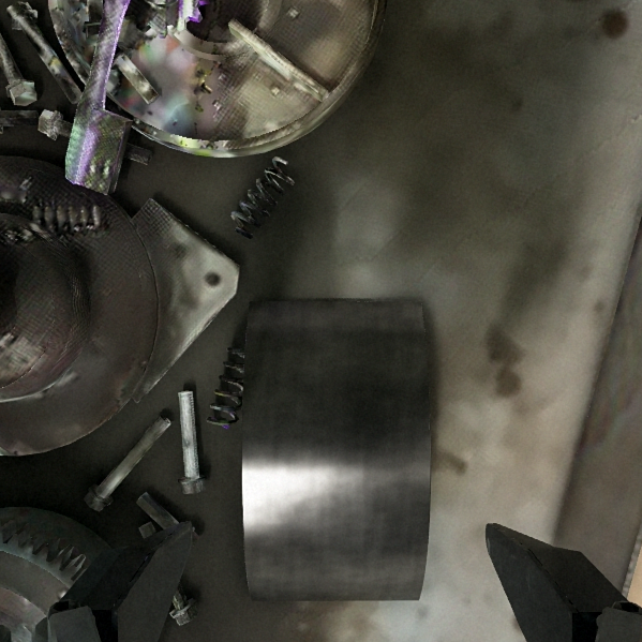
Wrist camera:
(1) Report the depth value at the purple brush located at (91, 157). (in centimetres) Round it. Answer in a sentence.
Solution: From where the picture was taken, the purple brush located at (91, 157) is about 20 centimetres away.
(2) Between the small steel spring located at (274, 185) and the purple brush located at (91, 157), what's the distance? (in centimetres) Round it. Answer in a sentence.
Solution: The 3D distance between the small steel spring located at (274, 185) and the purple brush located at (91, 157) comes to 6 centimetres.
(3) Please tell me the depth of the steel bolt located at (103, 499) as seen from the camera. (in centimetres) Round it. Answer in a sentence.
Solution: From where the picture was taken, the steel bolt located at (103, 499) is about 22 centimetres away.
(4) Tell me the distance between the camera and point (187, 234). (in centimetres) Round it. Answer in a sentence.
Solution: Relative to the camera, point (187, 234) sits at a depth of 22 centimetres.
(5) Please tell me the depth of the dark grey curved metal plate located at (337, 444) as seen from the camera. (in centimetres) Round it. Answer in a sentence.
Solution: Along the camera's viewing axis, the dark grey curved metal plate located at (337, 444) is 20 centimetres out.
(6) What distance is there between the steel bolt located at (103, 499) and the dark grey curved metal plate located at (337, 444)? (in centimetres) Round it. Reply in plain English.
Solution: Straight-line distance, the steel bolt located at (103, 499) to the dark grey curved metal plate located at (337, 444): 9 centimetres.
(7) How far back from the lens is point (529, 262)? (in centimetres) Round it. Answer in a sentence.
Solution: The distance between the lens and point (529, 262) is 22 centimetres.
